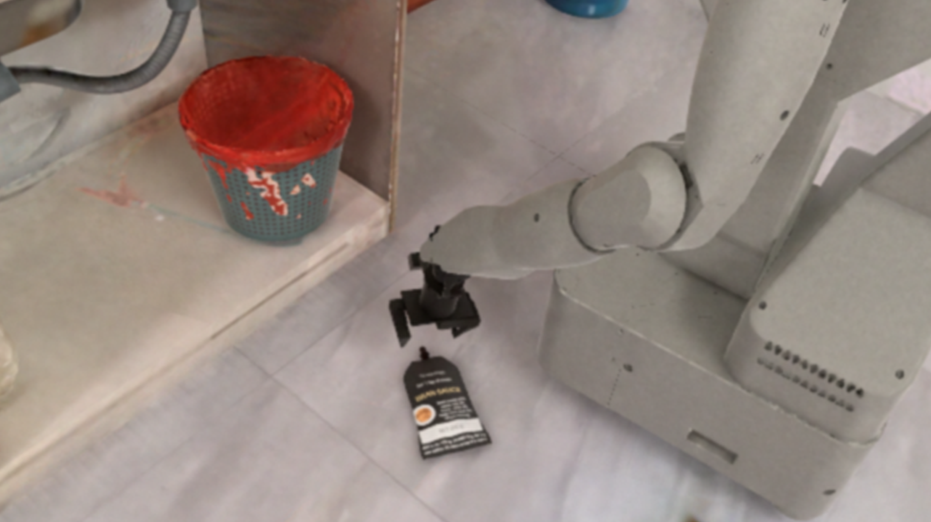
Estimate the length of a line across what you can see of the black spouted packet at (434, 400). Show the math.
Physical size ≈ 9.4 cm
Opposite edges: (411, 406), (467, 393)
Apparent size = √((467 - 411)² + (406 - 393)²) = 57 px
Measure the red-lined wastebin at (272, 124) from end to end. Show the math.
Physical size ≈ 31.4 cm
Opposite edges: (241, 58), (320, 224)
Apparent size = √((320 - 241)² + (224 - 58)²) = 184 px
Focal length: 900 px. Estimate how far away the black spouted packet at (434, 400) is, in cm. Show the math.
Depth = focal length × physical size / apparent size = 900 × 9.4 / 57 = 148.4 cm
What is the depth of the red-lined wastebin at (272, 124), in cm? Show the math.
Depth = focal length × physical size / apparent size = 900 × 31.4 / 184 = 153.6 cm
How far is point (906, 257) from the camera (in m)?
1.148
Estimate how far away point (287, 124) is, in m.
1.637
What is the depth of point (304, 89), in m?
1.590
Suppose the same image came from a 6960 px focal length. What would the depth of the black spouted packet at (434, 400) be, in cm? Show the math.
Depth = focal length × physical size / apparent size = 6960 × 9.4 / 57 = 1147.8 cm
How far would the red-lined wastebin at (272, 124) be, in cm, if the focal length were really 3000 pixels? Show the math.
Depth = focal length × physical size / apparent size = 3000 × 31.4 / 184 = 512.0 cm
